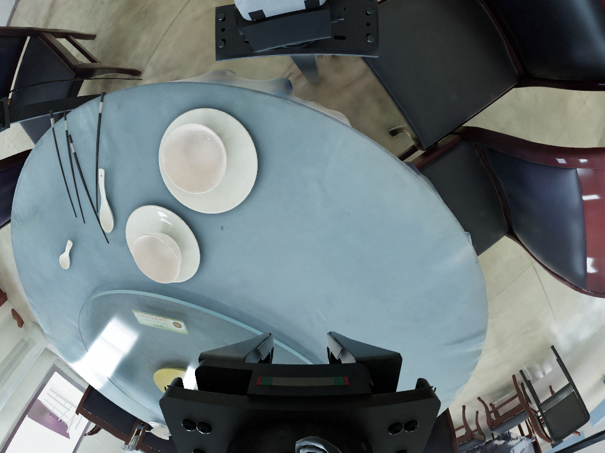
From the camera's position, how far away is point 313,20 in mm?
161

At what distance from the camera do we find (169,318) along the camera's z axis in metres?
0.580

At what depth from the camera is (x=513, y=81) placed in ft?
1.866

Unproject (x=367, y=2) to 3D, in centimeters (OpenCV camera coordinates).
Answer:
(7.9, -27.3, 24.6)

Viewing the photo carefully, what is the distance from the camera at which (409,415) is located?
0.246ft

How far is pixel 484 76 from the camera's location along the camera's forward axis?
568 millimetres

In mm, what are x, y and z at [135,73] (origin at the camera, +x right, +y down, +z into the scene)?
(-797, -729, 983)

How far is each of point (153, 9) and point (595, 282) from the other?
1.926m

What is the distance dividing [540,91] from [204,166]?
5.142 ft

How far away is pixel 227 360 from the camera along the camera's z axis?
0.326 ft

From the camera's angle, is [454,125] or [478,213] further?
[478,213]

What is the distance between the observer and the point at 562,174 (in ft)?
1.143

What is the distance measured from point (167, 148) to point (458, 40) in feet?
2.471

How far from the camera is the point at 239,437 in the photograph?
0.237 feet

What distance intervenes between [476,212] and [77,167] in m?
1.095

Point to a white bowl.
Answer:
(187,169)

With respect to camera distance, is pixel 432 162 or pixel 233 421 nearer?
pixel 233 421

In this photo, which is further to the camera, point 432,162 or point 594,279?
point 432,162
